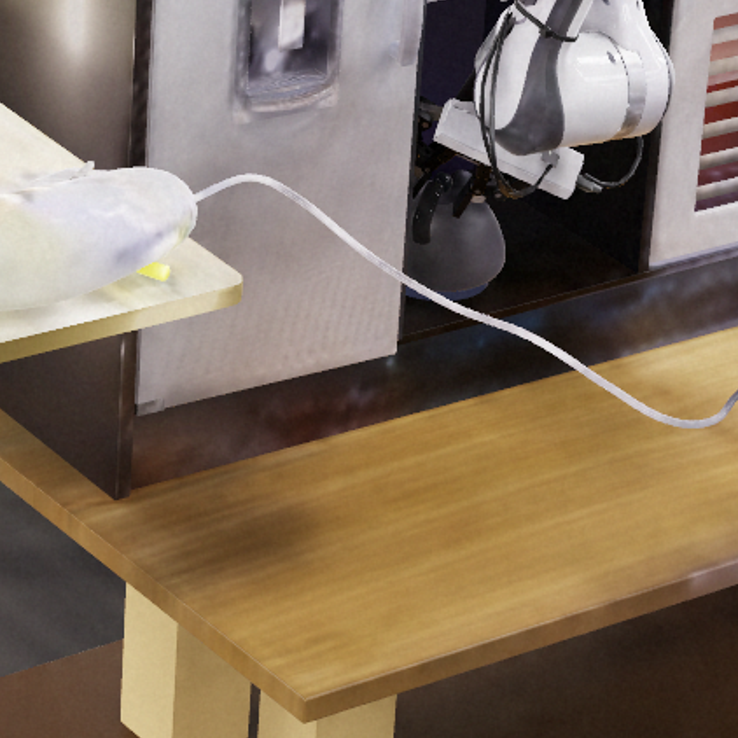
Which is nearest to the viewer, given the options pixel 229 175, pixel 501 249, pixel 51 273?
pixel 51 273

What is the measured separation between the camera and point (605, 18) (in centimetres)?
390.2

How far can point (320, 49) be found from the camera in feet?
12.937

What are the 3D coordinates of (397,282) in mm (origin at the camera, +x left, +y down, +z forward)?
(-26, -79, 4094)

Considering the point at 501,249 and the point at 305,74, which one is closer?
the point at 305,74

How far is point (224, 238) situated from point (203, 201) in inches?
1.84

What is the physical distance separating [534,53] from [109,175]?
0.427 m

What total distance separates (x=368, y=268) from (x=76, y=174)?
472mm

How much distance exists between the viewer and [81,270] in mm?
3530

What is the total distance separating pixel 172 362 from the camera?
13.084 feet

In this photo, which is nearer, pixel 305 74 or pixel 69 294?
pixel 69 294

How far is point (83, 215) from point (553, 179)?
0.596m

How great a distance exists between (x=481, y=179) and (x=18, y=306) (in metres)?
0.713

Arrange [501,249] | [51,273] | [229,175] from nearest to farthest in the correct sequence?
[51,273]
[229,175]
[501,249]

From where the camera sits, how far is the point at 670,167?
4263 millimetres

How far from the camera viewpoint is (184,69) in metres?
3.858

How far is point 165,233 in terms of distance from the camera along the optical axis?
11.727 ft

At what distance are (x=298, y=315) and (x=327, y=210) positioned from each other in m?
0.102

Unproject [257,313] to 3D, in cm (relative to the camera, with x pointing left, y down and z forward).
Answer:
(9.9, -4.9, 401.8)

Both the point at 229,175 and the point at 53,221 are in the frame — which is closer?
the point at 53,221

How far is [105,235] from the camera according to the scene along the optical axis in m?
3.538

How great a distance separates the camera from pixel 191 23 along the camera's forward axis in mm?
3842

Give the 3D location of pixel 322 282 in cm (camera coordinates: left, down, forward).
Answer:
(4.2, -7.8, 404.4)
